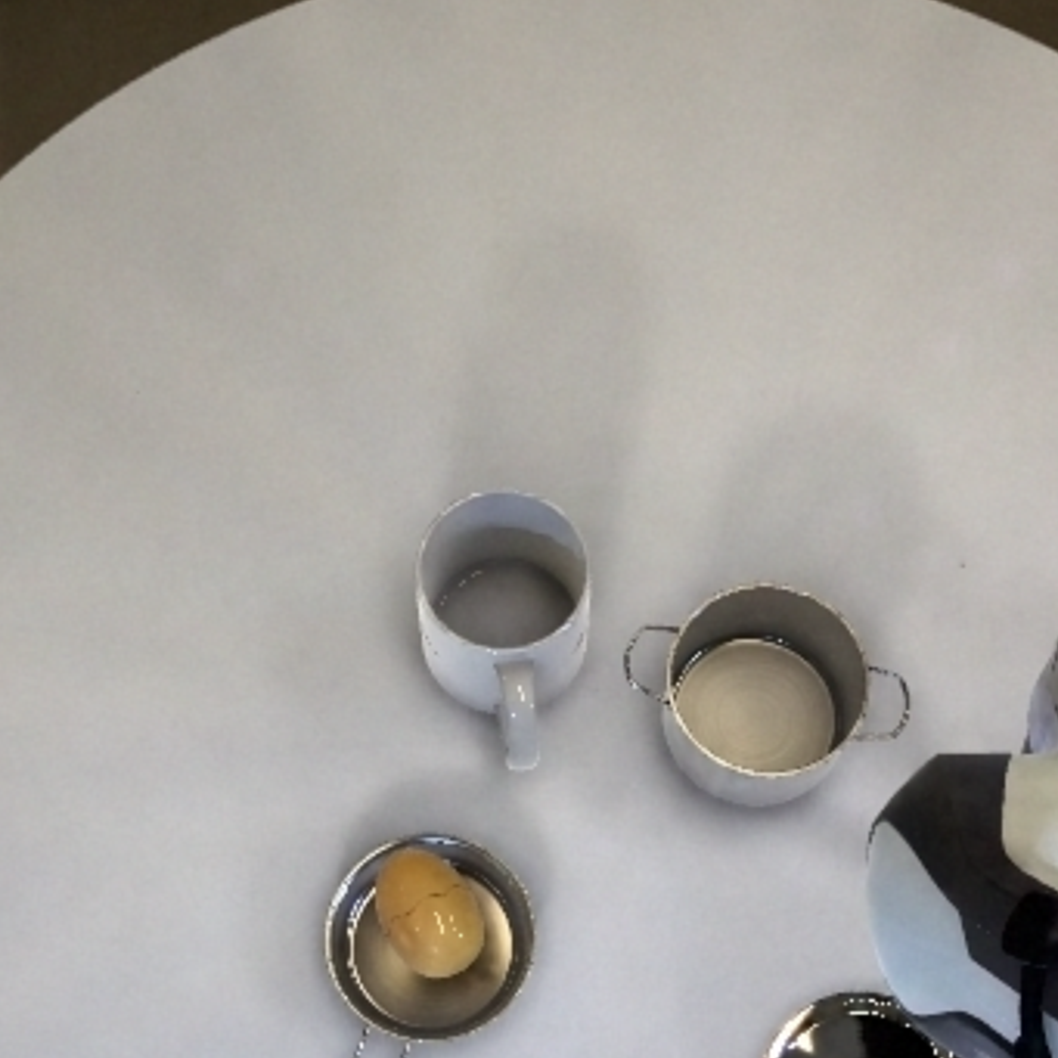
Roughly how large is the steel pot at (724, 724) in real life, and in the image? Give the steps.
Physical span ≈ 10.5 cm
Edge pixels: (667, 742), (854, 633)
Span in the image = √((854 − 667)² + (742 − 633)²) = 216 px
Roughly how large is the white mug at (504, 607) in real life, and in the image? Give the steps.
Physical span ≈ 13.0 cm
Edge pixels: (504, 487), (504, 747)
Span in the image = 747 − 487 = 260 px
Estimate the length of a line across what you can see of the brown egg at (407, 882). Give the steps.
Physical span ≈ 3.7 cm
Edge pixels: (375, 901), (446, 862)
Span in the image = √((446 − 375)² + (901 − 862)²) = 81 px
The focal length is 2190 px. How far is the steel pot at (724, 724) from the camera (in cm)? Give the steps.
Distance = focal length × physical span ÷ span in the image = 2190 × 10.5 ÷ 216 = 106.5 cm
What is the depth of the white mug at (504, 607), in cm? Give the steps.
Distance = focal length × physical span ÷ span in the image = 2190 × 13.0 ÷ 260 = 109.5 cm
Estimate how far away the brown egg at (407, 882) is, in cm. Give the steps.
Distance = focal length × physical span ÷ span in the image = 2190 × 3.7 ÷ 81 = 100.0 cm
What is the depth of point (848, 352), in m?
1.14
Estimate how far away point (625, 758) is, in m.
1.08
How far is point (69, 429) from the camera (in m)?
1.13
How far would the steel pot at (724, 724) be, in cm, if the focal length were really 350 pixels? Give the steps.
Distance = focal length × physical span ÷ span in the image = 350 × 10.5 ÷ 216 = 17.0 cm
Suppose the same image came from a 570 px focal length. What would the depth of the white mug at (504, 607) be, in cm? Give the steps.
Distance = focal length × physical span ÷ span in the image = 570 × 13.0 ÷ 260 = 28.5 cm
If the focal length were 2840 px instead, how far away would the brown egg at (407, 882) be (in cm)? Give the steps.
Distance = focal length × physical span ÷ span in the image = 2840 × 3.7 ÷ 81 = 129.7 cm
